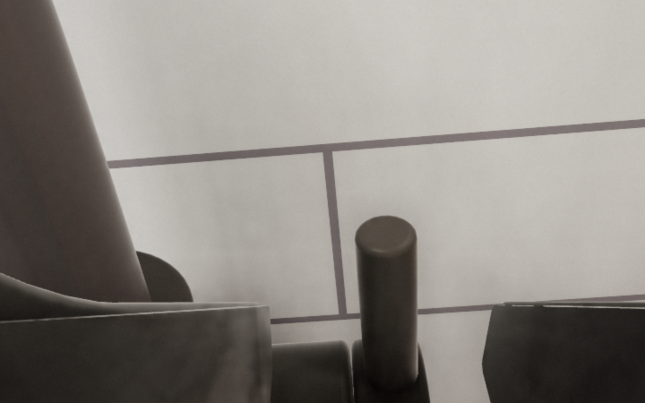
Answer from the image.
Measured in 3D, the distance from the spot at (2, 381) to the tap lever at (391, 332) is 7 centimeters.
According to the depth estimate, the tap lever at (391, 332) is 9 centimeters from the camera.
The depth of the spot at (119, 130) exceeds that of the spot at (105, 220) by 3 centimeters.
